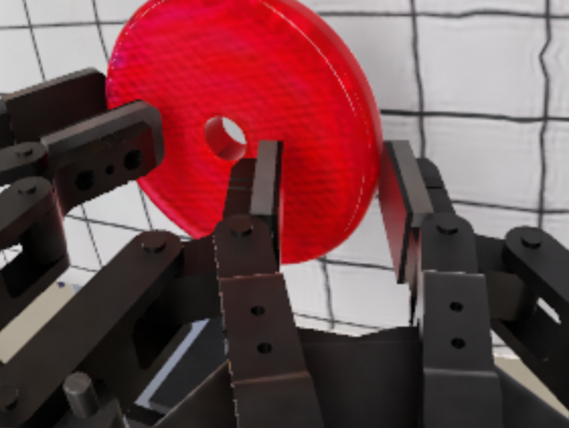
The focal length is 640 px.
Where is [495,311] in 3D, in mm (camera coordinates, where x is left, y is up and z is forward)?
(-48, -23, 140)

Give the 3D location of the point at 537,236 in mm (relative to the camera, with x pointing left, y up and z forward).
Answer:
(-55, -6, 133)

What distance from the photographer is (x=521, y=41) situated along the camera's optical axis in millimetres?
202

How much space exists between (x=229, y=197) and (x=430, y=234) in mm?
50

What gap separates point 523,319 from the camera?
140 millimetres

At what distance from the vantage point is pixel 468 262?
0.423 ft

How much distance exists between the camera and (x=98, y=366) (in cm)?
11.3

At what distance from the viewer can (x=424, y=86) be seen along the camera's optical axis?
0.227 m

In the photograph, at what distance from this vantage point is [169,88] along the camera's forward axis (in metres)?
0.193

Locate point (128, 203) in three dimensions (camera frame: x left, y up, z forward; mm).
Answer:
(81, 4, 327)

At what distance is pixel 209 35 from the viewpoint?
175mm

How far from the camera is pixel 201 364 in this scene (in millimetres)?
466

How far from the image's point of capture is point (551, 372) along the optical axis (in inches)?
5.01
